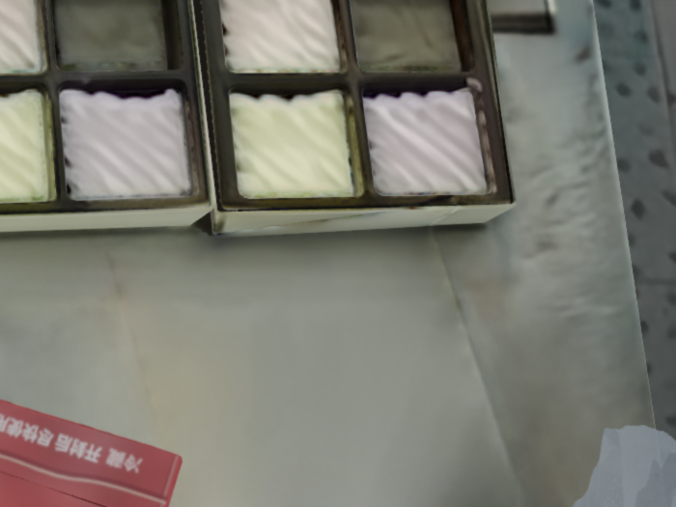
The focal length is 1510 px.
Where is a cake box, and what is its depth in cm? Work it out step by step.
Location: (283, 11)
Edges: (202, 91), (498, 74)
Apparent size = √((498 − 202)² + (91 − 74)²) = 296 px
Physical size ≈ 17.6 cm
Distance = focal length × physical size / apparent size = 1510 × 17.6 / 296 = 89.8 cm
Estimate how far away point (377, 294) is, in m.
0.87
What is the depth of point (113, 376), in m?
0.83
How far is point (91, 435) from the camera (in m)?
0.61
